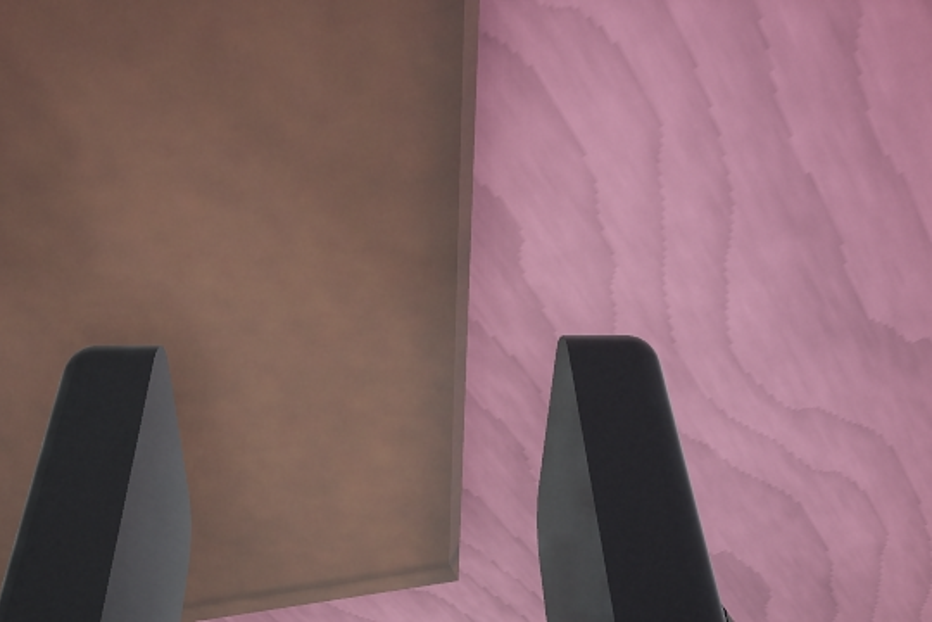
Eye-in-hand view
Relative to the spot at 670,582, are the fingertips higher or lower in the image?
higher

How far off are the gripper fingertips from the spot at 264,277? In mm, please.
approximately 19 millimetres

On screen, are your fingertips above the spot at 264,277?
no

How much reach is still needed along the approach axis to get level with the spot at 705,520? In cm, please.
approximately 2.5 centimetres

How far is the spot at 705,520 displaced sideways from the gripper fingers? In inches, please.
right 1.5 inches

